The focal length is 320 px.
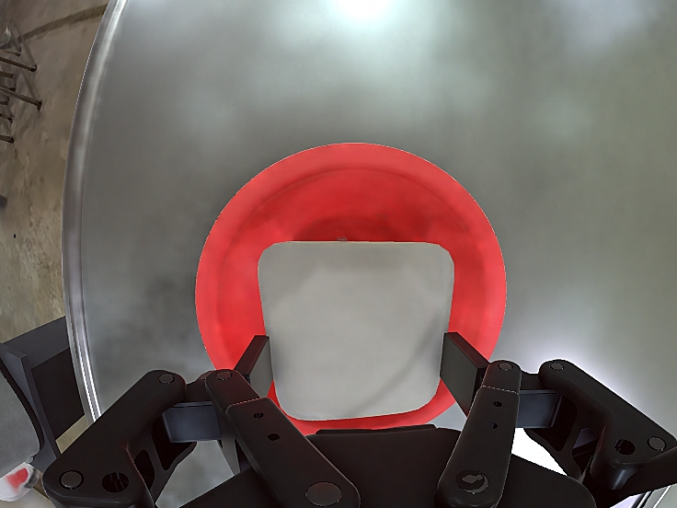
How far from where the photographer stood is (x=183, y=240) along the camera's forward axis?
21.2 cm

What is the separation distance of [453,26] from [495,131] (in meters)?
0.092

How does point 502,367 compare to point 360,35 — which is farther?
point 360,35

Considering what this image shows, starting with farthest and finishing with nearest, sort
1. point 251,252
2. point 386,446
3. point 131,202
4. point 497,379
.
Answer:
point 131,202 > point 251,252 > point 497,379 > point 386,446

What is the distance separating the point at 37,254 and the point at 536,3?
5.905ft

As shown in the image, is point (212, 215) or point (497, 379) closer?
point (497, 379)

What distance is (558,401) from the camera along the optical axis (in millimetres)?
79

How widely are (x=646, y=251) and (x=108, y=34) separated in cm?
56.7

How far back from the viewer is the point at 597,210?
213mm

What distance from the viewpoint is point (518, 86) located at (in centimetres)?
20.0

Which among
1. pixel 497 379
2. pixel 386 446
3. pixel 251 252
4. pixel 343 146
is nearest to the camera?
pixel 386 446

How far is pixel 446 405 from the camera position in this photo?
17.4cm

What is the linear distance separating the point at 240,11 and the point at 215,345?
24.4 cm

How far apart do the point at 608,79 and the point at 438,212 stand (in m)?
0.258

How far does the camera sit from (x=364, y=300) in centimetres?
12.9

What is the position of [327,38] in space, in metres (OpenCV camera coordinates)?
(-0.008, -0.158, 0.194)

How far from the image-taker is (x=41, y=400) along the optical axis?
280 millimetres

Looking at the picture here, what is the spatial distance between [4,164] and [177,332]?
72.59 inches

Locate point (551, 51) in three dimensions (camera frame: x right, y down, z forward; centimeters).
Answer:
(19.0, -17.8, 19.5)

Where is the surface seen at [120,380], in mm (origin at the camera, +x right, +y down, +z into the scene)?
(-199, 117, 227)

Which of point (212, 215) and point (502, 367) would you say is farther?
point (212, 215)

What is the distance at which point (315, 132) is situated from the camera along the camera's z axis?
20.4cm

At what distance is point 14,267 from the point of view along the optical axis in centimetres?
100.3
